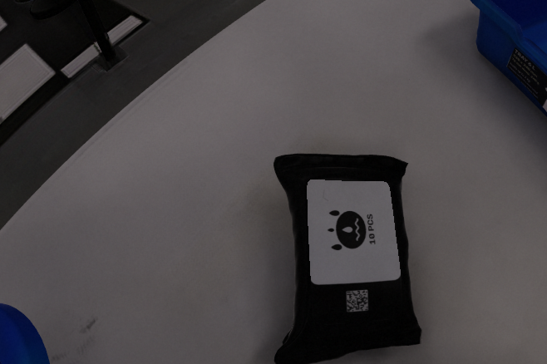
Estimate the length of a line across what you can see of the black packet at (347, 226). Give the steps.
Real size ≈ 13.0 cm
Opposite edges: (347, 154), (348, 353)
Apparent size = sqrt((348 - 347)^2 + (353 - 154)^2) = 199 px
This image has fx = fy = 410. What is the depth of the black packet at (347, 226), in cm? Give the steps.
Distance = focal length * real size / apparent size = 410 * 13.0 / 199 = 26.8 cm
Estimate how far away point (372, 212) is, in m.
0.248
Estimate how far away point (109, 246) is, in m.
0.285
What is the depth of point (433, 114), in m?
0.368
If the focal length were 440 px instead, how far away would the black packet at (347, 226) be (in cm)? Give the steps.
Distance = focal length * real size / apparent size = 440 * 13.0 / 199 = 28.7 cm
